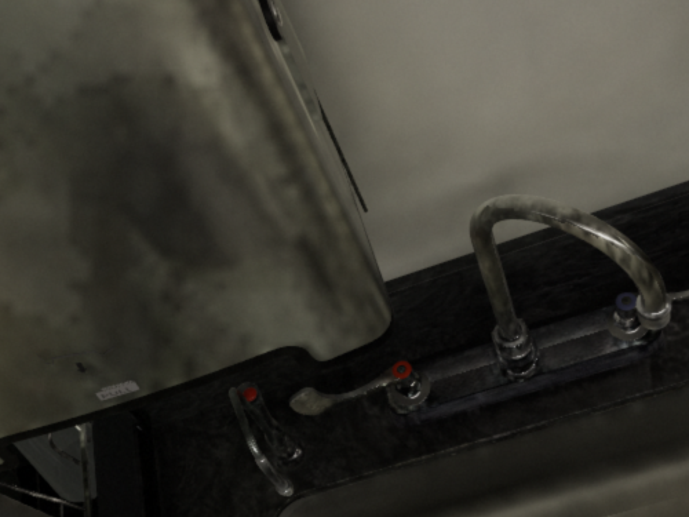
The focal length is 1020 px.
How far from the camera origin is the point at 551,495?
40.28 inches

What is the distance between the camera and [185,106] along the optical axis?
0.44m

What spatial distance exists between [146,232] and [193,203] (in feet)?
0.10

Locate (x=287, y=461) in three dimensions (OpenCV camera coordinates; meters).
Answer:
(-0.055, 0.193, 0.961)

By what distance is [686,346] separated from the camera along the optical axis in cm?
92.8

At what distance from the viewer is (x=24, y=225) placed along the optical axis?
1.558 ft

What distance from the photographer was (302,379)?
1.02 m

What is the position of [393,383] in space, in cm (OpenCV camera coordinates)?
(4.4, 11.3, 92.0)

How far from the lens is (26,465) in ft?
3.36

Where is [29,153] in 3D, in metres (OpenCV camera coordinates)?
(-0.137, -0.045, 0.440)

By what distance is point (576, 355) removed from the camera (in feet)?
3.04

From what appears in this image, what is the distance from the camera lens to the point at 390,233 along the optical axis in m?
0.88

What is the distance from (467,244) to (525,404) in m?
0.16

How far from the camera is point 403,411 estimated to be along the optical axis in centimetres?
94.2
